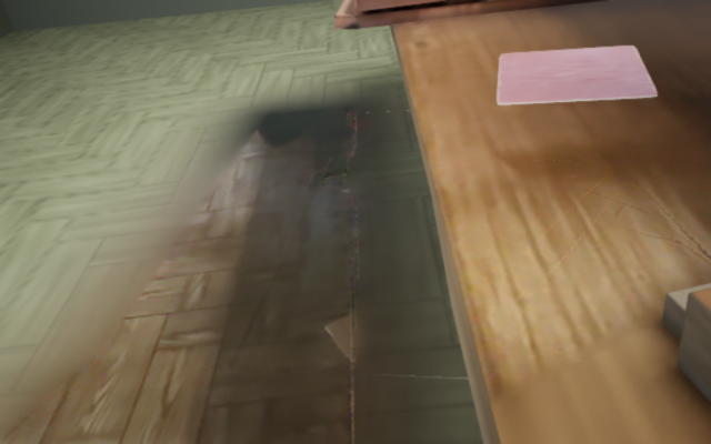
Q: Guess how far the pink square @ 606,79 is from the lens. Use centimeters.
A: Around 39.9cm.
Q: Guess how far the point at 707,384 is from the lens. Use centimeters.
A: Around 18.3cm.
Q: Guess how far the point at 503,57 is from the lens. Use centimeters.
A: Around 46.1cm.
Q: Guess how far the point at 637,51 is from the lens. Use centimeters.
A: Around 43.5cm.
